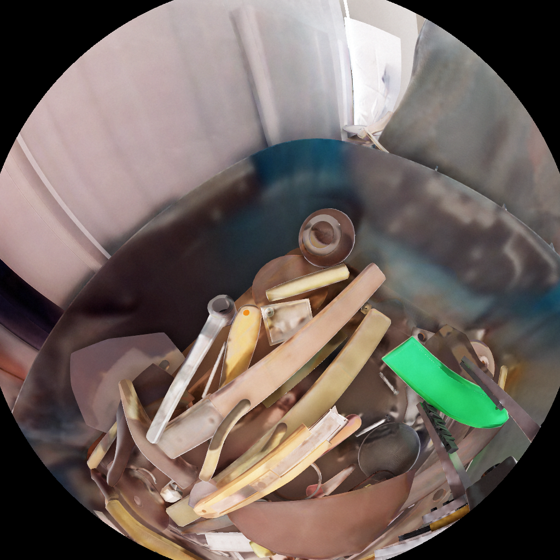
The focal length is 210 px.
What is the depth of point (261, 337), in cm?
20.9
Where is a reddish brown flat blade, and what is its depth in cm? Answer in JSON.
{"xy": [257, 510], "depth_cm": 9.3}
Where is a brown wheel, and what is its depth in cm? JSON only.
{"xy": [330, 249], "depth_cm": 21.6}
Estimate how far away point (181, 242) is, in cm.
15.9
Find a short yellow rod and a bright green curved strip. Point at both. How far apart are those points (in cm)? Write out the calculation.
Short yellow rod: pixel (271, 295), depth ≈ 21.1 cm
Bright green curved strip: pixel (437, 389), depth ≈ 10.4 cm
Difference across the image ≈ 13.8 cm
Depth difference = 21.1 − 10.4 = 10.7 cm
Distance = √(difference across the image² + depth difference²) = √(13.8² + 10.7²) = 17.5 cm
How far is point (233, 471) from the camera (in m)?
0.12
